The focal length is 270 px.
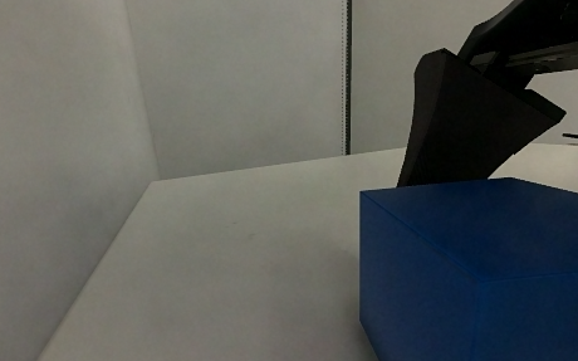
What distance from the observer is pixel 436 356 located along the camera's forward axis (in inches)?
1.97

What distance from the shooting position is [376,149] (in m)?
0.794

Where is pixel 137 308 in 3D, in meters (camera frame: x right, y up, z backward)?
(-0.065, -0.056, -0.111)

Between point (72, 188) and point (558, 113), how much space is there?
8.72 inches

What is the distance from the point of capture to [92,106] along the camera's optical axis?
193 millimetres

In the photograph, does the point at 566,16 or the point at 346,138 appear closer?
the point at 566,16

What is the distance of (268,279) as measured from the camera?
0.414 ft

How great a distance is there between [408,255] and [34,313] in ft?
0.414

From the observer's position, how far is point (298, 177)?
0.338m

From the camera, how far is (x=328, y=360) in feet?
0.269

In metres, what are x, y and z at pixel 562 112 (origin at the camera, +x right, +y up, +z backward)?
(0.104, 0.025, -0.108)

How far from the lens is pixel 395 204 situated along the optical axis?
0.236 feet

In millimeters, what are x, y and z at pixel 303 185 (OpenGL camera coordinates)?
(15, -7, -299)

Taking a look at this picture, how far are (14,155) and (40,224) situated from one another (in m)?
0.028

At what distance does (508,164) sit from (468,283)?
37.2cm

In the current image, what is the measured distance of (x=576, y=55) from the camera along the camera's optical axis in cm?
8.1

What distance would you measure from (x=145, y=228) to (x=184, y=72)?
15.38 inches

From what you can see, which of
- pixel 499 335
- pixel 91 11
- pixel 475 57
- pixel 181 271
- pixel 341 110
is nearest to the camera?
pixel 499 335

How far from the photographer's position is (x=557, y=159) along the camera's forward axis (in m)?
0.338

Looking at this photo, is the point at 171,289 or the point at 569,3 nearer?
the point at 569,3

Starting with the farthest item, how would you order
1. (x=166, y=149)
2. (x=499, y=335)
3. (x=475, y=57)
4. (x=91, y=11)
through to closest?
(x=166, y=149)
(x=91, y=11)
(x=475, y=57)
(x=499, y=335)

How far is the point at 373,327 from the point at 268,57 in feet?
1.825

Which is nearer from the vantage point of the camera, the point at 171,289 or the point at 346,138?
the point at 171,289
